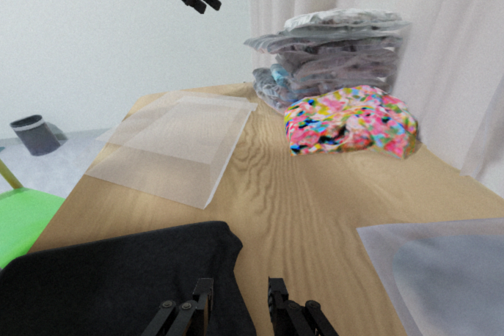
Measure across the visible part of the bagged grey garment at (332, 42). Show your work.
Actual span ≈ 32.3 cm
Endpoints: (245, 45), (403, 41)
Apparent span = √((403 - 245)² + (45 - 41)²) = 158 px
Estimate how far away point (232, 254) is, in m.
0.245
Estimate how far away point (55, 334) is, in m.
0.195
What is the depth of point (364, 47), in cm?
42.5
